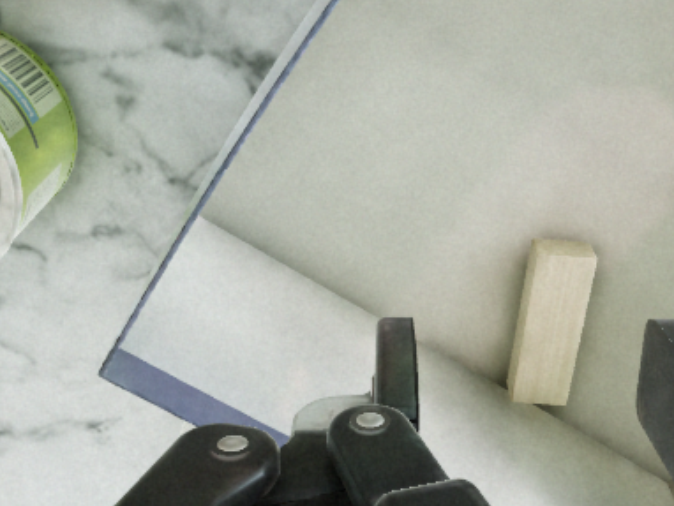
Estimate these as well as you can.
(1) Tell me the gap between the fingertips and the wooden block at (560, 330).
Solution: 7.7 inches
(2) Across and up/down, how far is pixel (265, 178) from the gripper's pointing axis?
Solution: left by 3.0 inches, then down by 0.4 inches
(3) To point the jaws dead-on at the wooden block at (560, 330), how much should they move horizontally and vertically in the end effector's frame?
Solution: right by 1.8 inches, then down by 3.0 inches
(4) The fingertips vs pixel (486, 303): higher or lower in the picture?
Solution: lower
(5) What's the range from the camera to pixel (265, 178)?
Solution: 13.5 inches
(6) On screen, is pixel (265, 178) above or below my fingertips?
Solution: above
